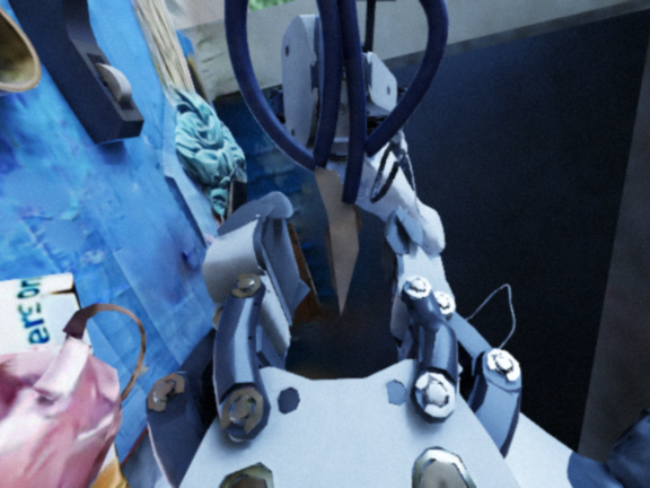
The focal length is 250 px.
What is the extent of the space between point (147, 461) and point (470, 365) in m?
0.81

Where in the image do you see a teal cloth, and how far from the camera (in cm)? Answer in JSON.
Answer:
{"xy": [192, 124], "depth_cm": 54.6}

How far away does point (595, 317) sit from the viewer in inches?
48.77

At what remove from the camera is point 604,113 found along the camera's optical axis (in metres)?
0.91

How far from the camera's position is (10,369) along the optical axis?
12.9 centimetres

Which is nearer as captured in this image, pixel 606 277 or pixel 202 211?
pixel 202 211

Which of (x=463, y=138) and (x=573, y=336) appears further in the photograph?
(x=573, y=336)

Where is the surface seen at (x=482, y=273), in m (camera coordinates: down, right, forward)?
(0.155, 0.829, 1.204)

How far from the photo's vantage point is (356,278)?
1.27 meters

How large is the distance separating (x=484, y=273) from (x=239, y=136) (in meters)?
1.32

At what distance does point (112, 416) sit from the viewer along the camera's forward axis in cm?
15.8

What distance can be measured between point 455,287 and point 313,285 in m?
0.74

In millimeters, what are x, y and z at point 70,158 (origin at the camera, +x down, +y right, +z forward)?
(-101, -294, 338)

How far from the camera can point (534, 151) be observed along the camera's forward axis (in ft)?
3.24

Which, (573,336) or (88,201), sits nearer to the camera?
(88,201)

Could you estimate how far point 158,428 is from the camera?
6.7 cm

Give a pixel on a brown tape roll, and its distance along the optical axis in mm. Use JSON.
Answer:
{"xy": [6, 38], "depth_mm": 272}

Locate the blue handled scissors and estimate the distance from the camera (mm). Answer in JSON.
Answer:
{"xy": [333, 12], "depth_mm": 100}

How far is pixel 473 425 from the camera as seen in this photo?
53 mm

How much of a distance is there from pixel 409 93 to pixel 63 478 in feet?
0.77
